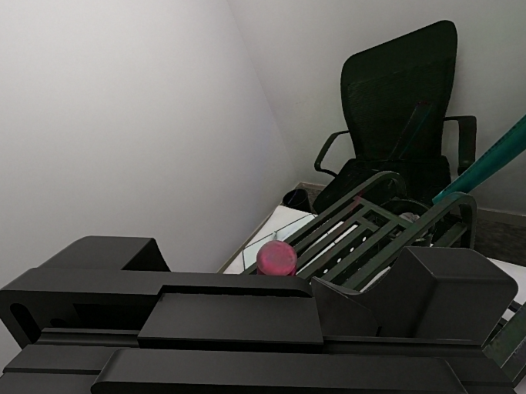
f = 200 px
For the fingers to point straight at the spot at pixel x=520, y=141, how much horizontal and vertical travel is needed?
right 22.8 centimeters, up 9.1 centimeters
Does the hand's line of travel pass the spot at pixel x=334, y=205 at a distance of 3 centimeters or less?
no
What forward advance puts the fingertips level with the spot at pixel x=520, y=141?
7.2 centimeters
From fingertips to the dark green utensil rack located at x=350, y=262, what's the distance?
8.8 centimeters
How much does the wrist need to advance for the fingertips to be even with the spot at pixel x=456, y=237?
8.7 centimeters
